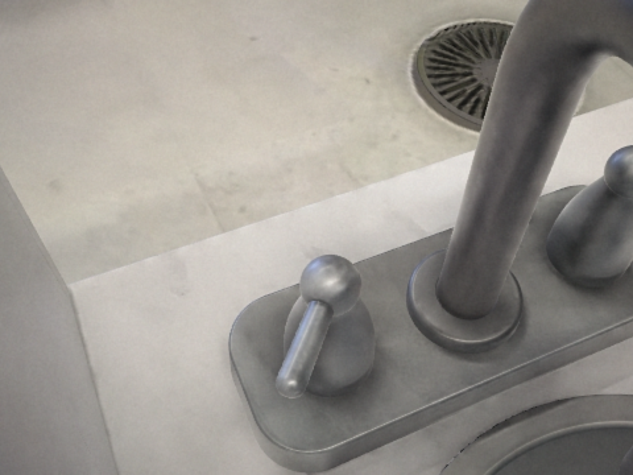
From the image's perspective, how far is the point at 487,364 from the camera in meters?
0.222

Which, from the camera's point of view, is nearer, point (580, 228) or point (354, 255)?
point (580, 228)

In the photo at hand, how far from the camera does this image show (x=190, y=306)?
252mm

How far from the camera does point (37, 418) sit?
13.9cm

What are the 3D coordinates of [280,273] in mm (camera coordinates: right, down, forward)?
(-13, 13, 260)

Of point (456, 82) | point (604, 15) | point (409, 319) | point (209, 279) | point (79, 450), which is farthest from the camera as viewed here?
point (456, 82)

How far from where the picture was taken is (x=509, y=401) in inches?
9.14

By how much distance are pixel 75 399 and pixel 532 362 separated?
138 millimetres

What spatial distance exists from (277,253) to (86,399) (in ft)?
0.287

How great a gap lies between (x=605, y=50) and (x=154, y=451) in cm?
17.6

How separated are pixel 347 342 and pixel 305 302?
0.019 m

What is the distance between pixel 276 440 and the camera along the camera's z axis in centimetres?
20.8

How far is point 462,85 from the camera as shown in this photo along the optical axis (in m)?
0.964

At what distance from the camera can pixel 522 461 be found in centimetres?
22.6

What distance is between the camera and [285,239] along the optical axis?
0.882ft

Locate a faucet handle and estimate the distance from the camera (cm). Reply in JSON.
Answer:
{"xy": [331, 362], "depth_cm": 19.9}

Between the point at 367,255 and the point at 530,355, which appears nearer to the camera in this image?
the point at 530,355

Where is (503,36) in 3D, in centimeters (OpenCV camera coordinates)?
(27.2, -29.3, 102.0)
